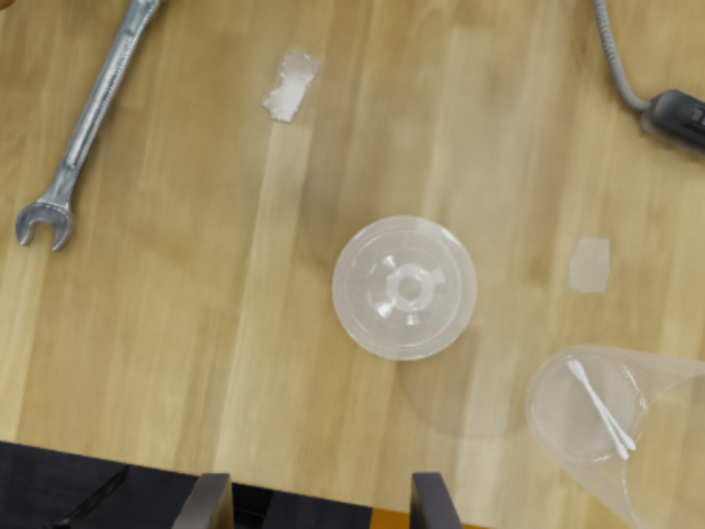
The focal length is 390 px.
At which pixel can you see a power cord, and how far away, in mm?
(698,126), 263 mm

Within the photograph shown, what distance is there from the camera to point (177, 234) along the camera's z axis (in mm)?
260

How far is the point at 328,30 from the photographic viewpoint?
274 millimetres

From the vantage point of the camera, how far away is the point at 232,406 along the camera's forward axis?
25.4 cm

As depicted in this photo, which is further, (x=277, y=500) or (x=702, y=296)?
(x=277, y=500)

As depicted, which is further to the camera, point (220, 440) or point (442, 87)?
point (442, 87)

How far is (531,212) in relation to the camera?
27.3cm

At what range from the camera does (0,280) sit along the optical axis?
0.827ft

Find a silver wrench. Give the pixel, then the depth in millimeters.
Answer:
[64, 180], 252 millimeters

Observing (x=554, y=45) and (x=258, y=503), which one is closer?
(x=554, y=45)

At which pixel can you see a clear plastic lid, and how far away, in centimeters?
(393, 260), 24.3 centimeters

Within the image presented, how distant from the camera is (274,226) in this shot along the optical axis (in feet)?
0.865

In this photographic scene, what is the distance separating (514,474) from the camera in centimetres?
26.0

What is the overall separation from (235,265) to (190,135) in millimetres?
92

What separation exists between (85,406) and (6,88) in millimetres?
219

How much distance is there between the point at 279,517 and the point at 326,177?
3.284ft

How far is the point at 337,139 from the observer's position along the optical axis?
0.270 meters

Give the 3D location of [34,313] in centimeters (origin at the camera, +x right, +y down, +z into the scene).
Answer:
(-21.5, 3.4, 25.2)

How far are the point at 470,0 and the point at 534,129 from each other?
0.312ft

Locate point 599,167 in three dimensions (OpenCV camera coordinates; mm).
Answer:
(163, -62, 277)
